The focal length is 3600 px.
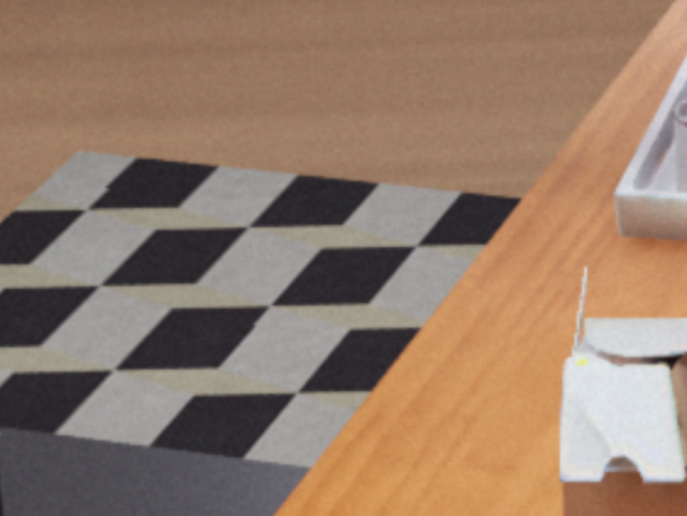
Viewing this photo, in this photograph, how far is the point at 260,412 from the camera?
3480 millimetres

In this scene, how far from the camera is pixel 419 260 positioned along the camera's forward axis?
3776mm

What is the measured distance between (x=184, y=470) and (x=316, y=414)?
39.22 inches

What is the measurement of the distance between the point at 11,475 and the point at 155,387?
1.057m

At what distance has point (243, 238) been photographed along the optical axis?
3.850 m

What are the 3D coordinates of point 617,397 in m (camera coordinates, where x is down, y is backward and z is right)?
(0.058, -1.507, 0.115)

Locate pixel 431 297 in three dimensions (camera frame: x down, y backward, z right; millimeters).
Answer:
(40, -3694, 90)

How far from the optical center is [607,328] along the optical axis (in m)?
1.561

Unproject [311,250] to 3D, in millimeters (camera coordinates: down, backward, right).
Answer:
(-8, -3812, -34)

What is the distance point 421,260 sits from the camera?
12.388 feet

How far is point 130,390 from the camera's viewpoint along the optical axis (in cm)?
353.7

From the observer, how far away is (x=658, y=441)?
1469 millimetres

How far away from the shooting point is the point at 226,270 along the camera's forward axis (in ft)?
12.397

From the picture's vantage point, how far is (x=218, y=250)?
382.4 centimetres
